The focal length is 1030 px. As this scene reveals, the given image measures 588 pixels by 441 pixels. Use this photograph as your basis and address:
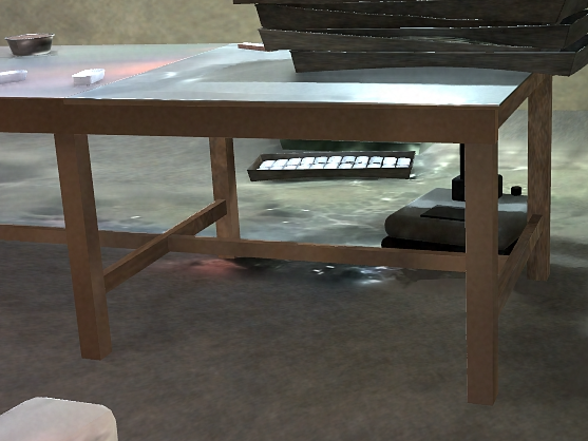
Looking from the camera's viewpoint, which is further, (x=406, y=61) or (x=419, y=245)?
(x=419, y=245)

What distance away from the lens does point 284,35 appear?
9.754ft

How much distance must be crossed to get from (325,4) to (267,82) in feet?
0.90

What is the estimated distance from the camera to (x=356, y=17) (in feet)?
9.39

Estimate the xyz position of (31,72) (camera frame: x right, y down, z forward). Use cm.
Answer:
(-86.0, -48.5, 337.0)

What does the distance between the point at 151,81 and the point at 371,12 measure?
2.207ft

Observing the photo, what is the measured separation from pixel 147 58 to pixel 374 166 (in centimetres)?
192.2

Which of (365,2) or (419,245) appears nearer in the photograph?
(365,2)

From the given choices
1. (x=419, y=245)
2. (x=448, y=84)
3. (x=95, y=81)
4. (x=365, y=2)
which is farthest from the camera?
(x=419, y=245)

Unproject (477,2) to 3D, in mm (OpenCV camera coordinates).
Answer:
(479, -569, 2685)

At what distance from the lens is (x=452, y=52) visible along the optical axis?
9.129ft

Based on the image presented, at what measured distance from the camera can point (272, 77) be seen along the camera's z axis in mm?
2952

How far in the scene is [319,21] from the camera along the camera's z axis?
2.91m

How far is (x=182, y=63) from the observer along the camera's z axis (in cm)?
336.0

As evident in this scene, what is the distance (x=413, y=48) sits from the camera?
2.82 meters

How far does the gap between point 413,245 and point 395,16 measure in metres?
1.11

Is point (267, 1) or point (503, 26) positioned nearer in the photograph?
point (503, 26)

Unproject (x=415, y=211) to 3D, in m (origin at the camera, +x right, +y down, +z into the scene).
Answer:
(0.444, -0.033, 3.765)

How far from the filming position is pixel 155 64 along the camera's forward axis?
337.2cm

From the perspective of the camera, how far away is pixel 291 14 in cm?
294.0

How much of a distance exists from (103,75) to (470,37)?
3.774 feet

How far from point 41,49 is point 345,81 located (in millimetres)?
1518

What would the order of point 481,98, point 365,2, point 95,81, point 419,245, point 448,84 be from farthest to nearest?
point 419,245 → point 95,81 → point 365,2 → point 448,84 → point 481,98
